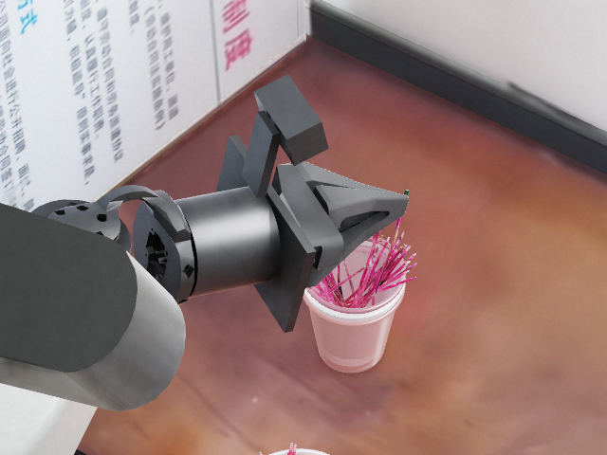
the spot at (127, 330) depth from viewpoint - 0.49 meters.
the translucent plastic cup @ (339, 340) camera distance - 1.49 meters.
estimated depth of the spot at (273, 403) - 1.51 meters.
